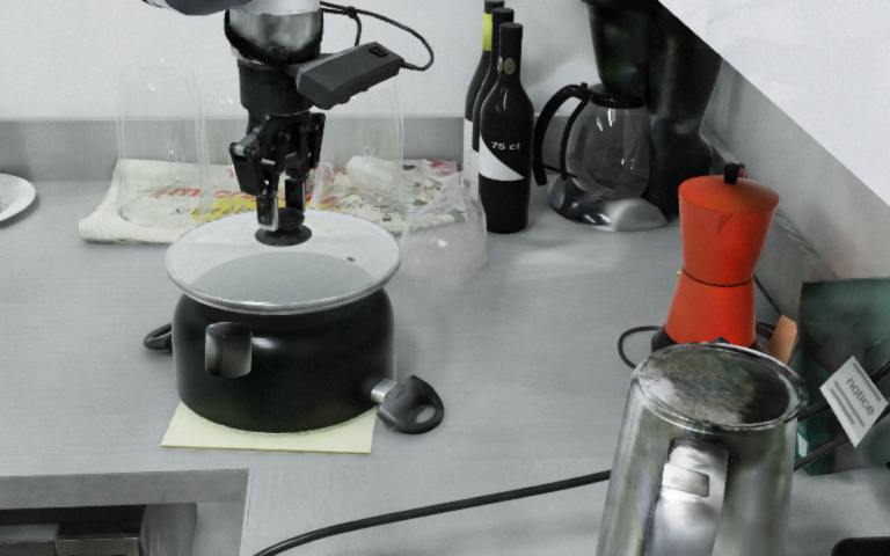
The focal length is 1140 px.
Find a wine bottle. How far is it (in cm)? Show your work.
Pixel: (498, 173)
Opposite edges: (503, 233), (510, 22)
Apparent span = sqrt((510 - 503)**2 + (233 - 22)**2) = 211 px
Real span ~ 29.5 cm
Depth = focal length * real span / apparent span = 1140 * 29.5 / 211 = 159.4 cm
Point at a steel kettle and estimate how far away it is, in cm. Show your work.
Pixel: (688, 426)
Opposite edges: (617, 440), (793, 465)
Apparent span = sqrt((793 - 617)**2 + (465 - 440)**2) = 178 px
Real span ~ 12.0 cm
Depth = focal length * real span / apparent span = 1140 * 12.0 / 178 = 76.9 cm
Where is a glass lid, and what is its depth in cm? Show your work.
Pixel: (204, 266)
Opposite edges: (164, 261), (400, 261)
Apparent span = 400 - 164 = 236 px
Real span ~ 24.2 cm
Depth = focal length * real span / apparent span = 1140 * 24.2 / 236 = 116.9 cm
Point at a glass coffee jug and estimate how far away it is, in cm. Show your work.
Pixel: (603, 136)
Opposite edges: (589, 192), (595, 82)
Apparent span = sqrt((595 - 589)**2 + (192 - 82)**2) = 110 px
Real span ~ 16.0 cm
Depth = focal length * real span / apparent span = 1140 * 16.0 / 110 = 165.8 cm
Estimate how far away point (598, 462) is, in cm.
113.7
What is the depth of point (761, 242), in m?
1.20
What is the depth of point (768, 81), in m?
0.58
